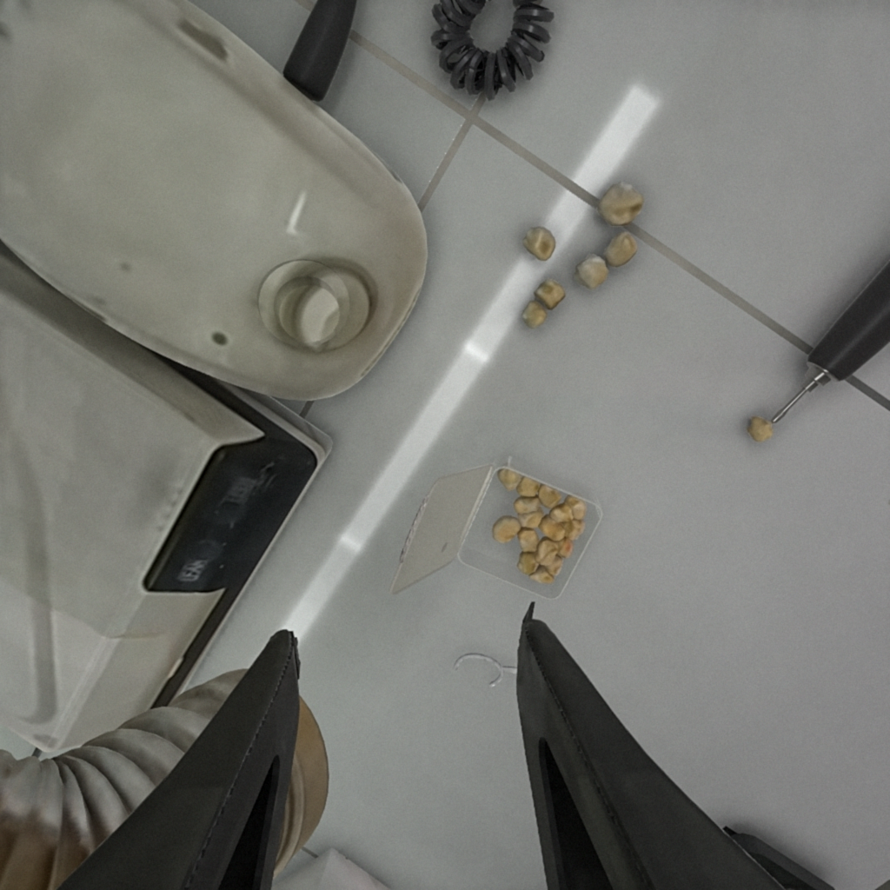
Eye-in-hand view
The distance separating the loose crown seen at (536, 244) from the fingertips is 0.171 metres.
To line up with the black rotary handpiece, the gripper must shift right.
Depth-wise, along the approach, the point at (37, 508) lies in front of the fingers by 0.107 metres.
The lateral correction needed for the point at (37, 508) is to the left.
Measured left/right from the fingertips, the point at (2, 308) sits 0.149 metres to the left.
The left/right gap between the gripper fingers and the point at (141, 29) measures 0.075 metres to the left.
